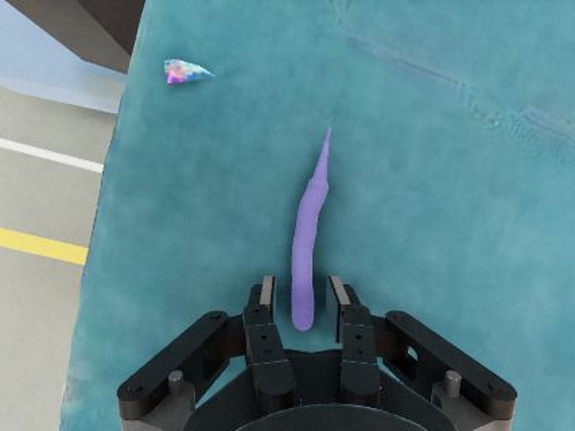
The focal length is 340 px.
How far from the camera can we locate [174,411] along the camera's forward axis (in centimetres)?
11.4

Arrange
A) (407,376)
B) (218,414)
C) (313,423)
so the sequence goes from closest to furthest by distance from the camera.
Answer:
(313,423), (218,414), (407,376)

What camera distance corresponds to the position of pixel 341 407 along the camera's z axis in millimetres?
75

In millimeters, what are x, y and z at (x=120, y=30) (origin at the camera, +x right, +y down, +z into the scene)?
(-221, -245, 452)

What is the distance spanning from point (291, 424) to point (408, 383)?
95mm

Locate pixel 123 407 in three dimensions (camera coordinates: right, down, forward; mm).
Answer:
(-53, 61, 109)

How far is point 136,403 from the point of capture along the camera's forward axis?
0.109 meters

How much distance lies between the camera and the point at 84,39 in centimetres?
48.5

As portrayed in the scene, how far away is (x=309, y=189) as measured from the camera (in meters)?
0.204

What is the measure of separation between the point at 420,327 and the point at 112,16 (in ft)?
1.616

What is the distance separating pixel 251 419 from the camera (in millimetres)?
103

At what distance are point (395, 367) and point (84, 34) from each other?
0.546 metres

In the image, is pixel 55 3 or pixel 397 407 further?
pixel 55 3

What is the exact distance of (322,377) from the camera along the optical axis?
12.1 centimetres

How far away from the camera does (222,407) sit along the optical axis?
10.8cm

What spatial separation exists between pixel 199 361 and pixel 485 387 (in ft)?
0.340
